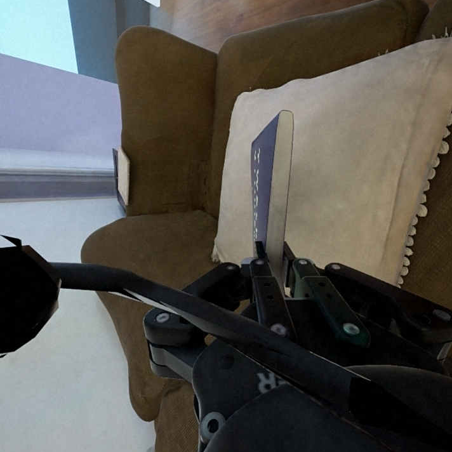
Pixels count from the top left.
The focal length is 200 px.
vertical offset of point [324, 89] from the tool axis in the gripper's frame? 7.2in up
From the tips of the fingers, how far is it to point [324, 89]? 12.0in
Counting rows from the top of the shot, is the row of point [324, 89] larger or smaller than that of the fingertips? smaller
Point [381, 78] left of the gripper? no
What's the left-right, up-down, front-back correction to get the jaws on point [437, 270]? 11.8in right, 3.8in down, 4.9in forward
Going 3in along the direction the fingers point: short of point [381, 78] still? yes
